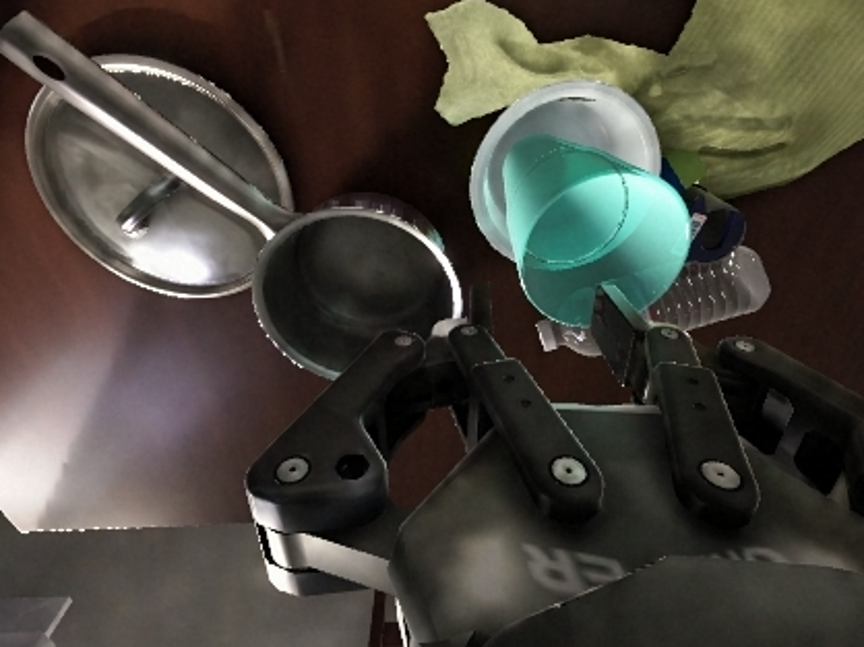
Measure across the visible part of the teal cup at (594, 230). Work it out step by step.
Physical size ~ 9.0 cm
Edge pixels: (508, 230), (690, 230)
Size in the image = 690 - 508 = 182 px
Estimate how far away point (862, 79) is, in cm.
29.6
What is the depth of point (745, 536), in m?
0.069
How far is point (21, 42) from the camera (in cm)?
20.7
